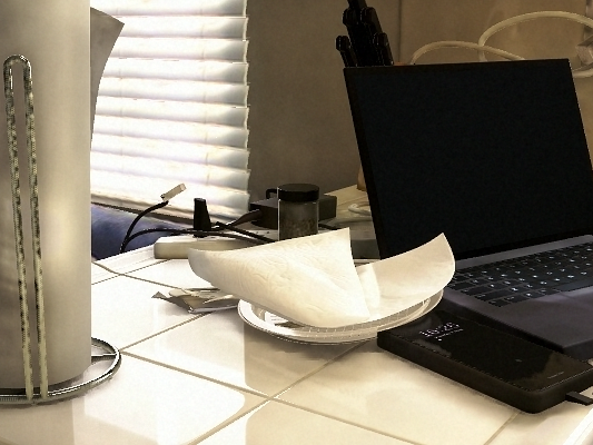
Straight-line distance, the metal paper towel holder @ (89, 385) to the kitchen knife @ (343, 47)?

~73.4 cm

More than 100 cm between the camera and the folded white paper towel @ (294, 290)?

no

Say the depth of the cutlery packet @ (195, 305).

~78.6 cm

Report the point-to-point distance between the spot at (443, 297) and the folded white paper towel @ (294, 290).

~14.7 cm

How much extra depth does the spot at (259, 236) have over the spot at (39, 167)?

~36.4 cm

